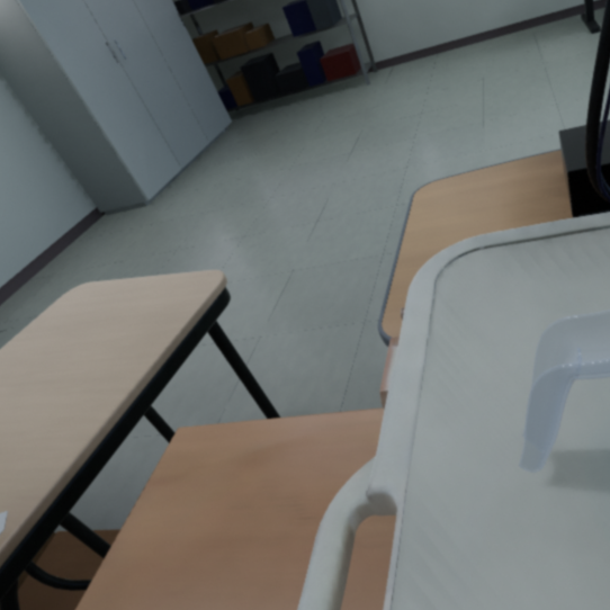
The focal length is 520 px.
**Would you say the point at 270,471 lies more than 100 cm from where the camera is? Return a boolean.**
false

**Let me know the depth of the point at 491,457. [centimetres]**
23.7 cm or so.

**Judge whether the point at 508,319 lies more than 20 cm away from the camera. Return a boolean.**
true

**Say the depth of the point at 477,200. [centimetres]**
Looks like 84.9 cm.

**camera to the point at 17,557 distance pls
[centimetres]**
That's 73.7 cm.

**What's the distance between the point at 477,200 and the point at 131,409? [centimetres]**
approx 65.7 cm

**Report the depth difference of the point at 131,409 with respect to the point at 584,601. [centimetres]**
Around 70.7 cm, I think.

